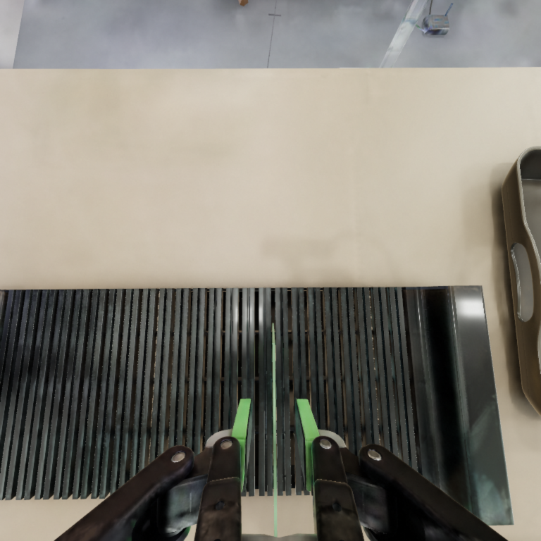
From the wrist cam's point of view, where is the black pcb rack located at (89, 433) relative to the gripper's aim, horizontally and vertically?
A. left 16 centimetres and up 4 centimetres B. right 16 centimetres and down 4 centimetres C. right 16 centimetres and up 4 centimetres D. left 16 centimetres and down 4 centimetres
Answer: D
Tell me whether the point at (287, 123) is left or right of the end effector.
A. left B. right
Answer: B
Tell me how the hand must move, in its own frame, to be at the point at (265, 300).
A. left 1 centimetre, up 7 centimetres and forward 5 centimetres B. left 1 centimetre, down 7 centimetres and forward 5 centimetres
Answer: A
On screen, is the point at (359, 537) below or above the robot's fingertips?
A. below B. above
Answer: A
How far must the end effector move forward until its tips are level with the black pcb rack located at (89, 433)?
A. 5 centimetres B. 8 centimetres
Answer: A
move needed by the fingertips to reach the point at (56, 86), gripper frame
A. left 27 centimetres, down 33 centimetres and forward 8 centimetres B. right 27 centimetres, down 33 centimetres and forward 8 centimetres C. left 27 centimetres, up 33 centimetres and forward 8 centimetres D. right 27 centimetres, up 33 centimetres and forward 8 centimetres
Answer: C
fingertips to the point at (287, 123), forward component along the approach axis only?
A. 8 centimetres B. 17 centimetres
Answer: A
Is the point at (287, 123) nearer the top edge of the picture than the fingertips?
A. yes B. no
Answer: A
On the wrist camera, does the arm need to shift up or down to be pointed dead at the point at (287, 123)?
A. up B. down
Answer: A
